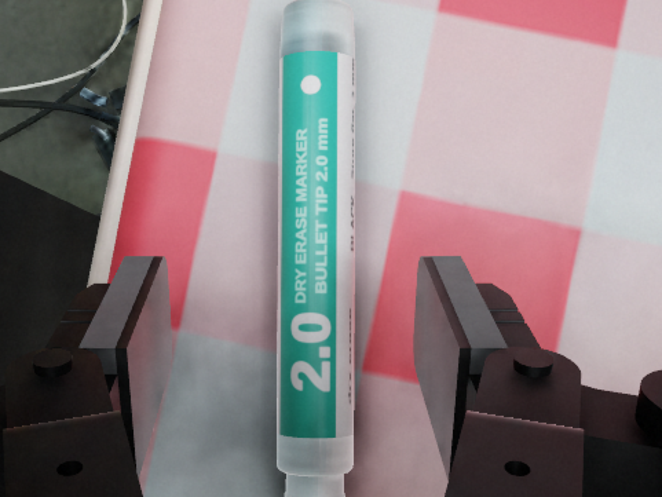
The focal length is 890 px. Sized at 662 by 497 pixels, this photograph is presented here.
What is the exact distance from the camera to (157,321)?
0.145 meters

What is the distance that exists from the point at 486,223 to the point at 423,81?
35 mm

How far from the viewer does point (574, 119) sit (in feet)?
0.663

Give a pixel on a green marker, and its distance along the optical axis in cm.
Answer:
[300,349], 18.2 cm

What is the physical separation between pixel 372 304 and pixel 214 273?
36 mm

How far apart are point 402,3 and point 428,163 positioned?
3.7 cm

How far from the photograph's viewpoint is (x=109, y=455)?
0.086m

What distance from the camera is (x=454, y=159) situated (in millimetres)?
201

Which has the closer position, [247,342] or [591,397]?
[591,397]

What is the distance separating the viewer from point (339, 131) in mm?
186

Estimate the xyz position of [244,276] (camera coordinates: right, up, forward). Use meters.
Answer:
(-0.019, -0.006, 0.197)

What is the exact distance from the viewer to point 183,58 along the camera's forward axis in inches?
7.90

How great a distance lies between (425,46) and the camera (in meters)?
0.202

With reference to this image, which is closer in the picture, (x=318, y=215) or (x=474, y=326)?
(x=474, y=326)

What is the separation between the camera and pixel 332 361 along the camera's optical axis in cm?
18.2

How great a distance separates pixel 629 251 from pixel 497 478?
0.426 ft

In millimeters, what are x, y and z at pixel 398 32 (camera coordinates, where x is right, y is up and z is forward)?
(15, 48, 202)

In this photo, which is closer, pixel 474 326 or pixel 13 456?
pixel 13 456
